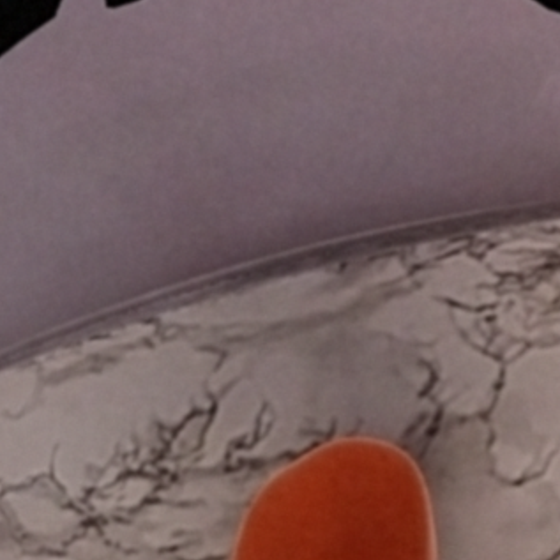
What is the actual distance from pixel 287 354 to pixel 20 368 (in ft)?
0.562

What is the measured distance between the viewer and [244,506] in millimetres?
142

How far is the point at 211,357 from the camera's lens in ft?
0.638

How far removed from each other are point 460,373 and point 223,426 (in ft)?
0.366

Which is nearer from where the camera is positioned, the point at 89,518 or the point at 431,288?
the point at 89,518

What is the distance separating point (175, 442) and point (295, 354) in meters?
0.070

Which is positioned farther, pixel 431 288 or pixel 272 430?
pixel 431 288

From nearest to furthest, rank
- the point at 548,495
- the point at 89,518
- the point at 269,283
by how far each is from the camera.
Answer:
the point at 548,495 → the point at 89,518 → the point at 269,283

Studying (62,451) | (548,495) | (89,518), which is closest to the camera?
(548,495)

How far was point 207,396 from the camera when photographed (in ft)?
0.589

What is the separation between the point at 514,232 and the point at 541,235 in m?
0.020

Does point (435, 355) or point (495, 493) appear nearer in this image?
point (495, 493)

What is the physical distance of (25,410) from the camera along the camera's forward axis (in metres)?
0.191

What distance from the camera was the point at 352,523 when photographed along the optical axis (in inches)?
2.81

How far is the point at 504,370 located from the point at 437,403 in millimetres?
40

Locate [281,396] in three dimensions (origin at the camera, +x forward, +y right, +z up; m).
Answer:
(0.174, 0.001, -0.052)

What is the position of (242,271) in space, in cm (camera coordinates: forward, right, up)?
(24.5, -2.3, 0.6)

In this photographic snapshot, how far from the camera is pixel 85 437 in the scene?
174mm

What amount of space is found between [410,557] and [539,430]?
0.116m

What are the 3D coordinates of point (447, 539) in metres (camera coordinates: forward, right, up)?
(0.119, 0.064, -0.097)

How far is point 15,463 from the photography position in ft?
0.554

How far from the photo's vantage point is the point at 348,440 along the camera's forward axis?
0.101 m

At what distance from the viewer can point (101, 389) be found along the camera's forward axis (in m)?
0.192
